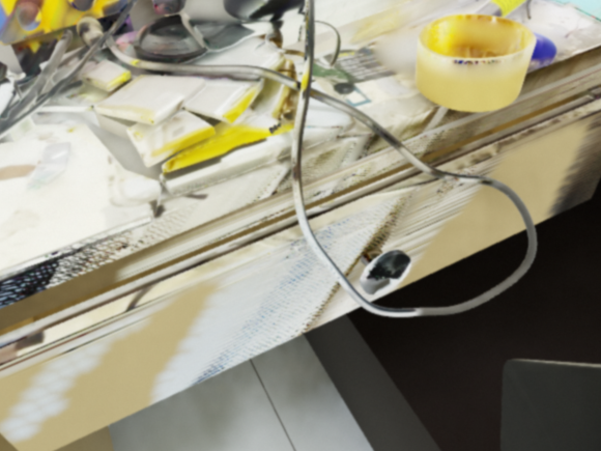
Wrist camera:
**How far does the TCP still need to travel forward to reach the level of point 188,320, in cm?**
27.3 centimeters

**How far does the TCP still need to travel forward to reach the level of the dark tape roll at 167,35, in cm?**
35.0 centimeters

**How far does the TCP still need to travel forward to reach the level of the yellow tub at 467,46, in cm?**
32.4 centimeters

**How far does the TCP still need to travel forward to reach the level of the white flat sheet at 6,225, in cm?**
24.3 centimeters

**How far does the TCP still need to travel forward to reach the level of point 360,249, in cm?**
30.9 centimeters

**alignment move for the dark tape roll at 167,35, in cm?**
4.8 centimeters left, 11.3 centimeters up

